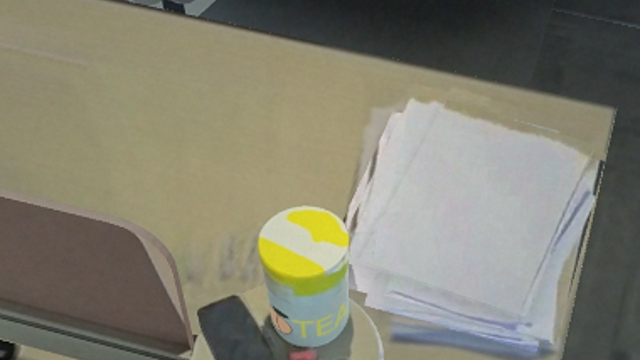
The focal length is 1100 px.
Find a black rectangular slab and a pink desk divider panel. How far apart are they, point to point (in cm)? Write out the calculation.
Black rectangular slab: pixel (231, 330), depth ≈ 106.9 cm
Pink desk divider panel: pixel (145, 300), depth ≈ 105.3 cm
Offset across the image ≈ 8.5 cm
Depth offset = 106.9 − 105.3 = 1.6 cm
Total distance = √(offset across the image² + depth offset²) = √(8.5² + 1.6²) = 8.6 cm
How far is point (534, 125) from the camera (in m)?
1.479
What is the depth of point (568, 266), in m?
1.337
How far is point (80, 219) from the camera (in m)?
0.980
